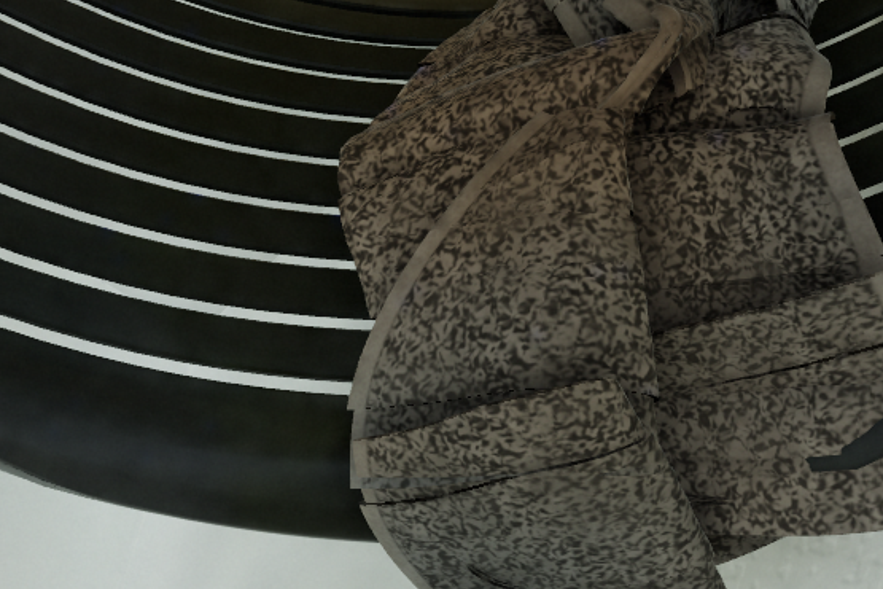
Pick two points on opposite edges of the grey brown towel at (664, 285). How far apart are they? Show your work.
Real span ≈ 16.9 cm
Opposite edges: (362, 351), (881, 239)
Span in the image = √((881 - 362)² + (351 - 239)²) = 531 px
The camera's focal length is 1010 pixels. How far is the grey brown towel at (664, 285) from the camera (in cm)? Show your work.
Depth = focal length · real span / span in the image = 1010 · 16.9 / 531 = 32.1 cm
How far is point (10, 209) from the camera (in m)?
0.372
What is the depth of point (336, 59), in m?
0.455
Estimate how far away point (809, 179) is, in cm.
33.1
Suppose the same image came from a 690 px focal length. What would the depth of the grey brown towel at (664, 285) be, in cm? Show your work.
Depth = focal length · real span / span in the image = 690 · 16.9 / 531 = 22.0 cm
